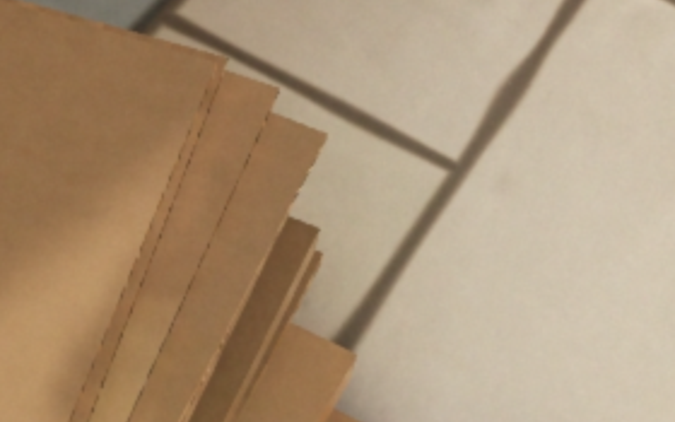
Query: I'd like the distance from the camera to the spot at pixel [136, 280].
Result: The depth at the spot at pixel [136, 280] is 0.419 meters.
Query: How far away does the spot at pixel [177, 150] sit from the point where this was shot?
Result: The spot at pixel [177, 150] sits 0.445 meters from the camera.
Query: I'd like to know which is nearer the camera: the spot at pixel [167, 189] or the spot at pixel [362, 268].
Result: Of the spot at pixel [167, 189] and the spot at pixel [362, 268], the camera is closer to the spot at pixel [167, 189].
Query: How much distance separates the camera from the spot at pixel [276, 165]?
Result: In camera coordinates, the spot at pixel [276, 165] has a depth of 0.459 meters.
Query: Please determine whether the spot at pixel [276, 396] is closer to the camera than the spot at pixel [302, 61]. Answer yes or no.
Result: yes
Query: How far are the spot at pixel [276, 396] and the spot at pixel [302, 61] from each other?
Result: The estimated distance from the spot at pixel [302, 61] to the spot at pixel [276, 396] is 0.169 meters.
